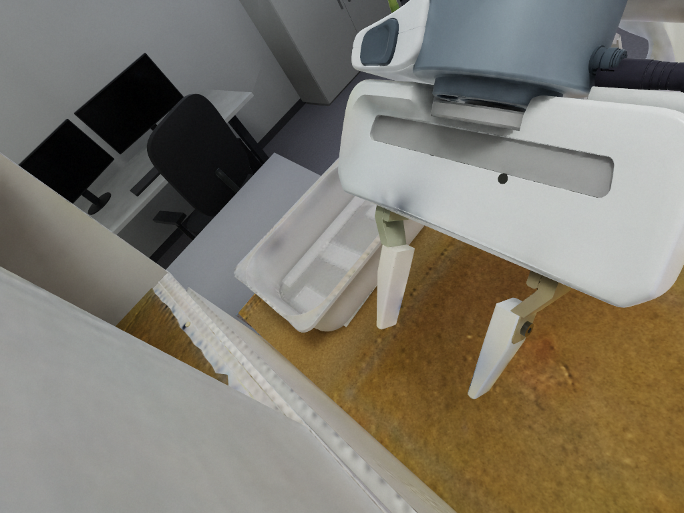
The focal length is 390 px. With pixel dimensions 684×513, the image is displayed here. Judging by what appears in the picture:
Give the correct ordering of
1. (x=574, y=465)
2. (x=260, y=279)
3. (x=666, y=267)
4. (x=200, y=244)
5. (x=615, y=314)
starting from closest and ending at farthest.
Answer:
(x=666, y=267) → (x=574, y=465) → (x=615, y=314) → (x=260, y=279) → (x=200, y=244)

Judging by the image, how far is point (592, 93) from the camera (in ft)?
0.544

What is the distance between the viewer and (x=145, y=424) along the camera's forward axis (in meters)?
0.170

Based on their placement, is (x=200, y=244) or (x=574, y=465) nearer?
(x=574, y=465)

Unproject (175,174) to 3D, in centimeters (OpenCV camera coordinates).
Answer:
(-81.0, -39.8, 189.3)

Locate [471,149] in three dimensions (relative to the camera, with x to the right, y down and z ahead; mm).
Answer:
(66, -55, 200)

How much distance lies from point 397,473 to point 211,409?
28.7cm

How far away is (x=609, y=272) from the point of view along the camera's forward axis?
0.514 ft

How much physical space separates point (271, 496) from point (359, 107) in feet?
0.750

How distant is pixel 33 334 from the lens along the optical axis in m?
0.168

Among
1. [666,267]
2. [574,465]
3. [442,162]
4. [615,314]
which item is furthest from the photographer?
[615,314]

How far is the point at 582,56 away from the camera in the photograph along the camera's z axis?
159 mm

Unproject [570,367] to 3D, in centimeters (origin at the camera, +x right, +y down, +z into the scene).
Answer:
(31.9, 15.5, 54.5)

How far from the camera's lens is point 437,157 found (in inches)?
8.44

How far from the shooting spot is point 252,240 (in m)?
1.456

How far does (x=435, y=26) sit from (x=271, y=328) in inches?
29.69

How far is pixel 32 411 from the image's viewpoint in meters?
0.125

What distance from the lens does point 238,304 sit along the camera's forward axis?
1.277 meters

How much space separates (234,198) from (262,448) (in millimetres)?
1555

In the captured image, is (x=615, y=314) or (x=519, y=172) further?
(x=615, y=314)

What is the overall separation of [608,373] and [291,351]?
534 mm

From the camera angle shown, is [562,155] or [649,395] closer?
[562,155]

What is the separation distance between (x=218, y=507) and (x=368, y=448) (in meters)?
0.345
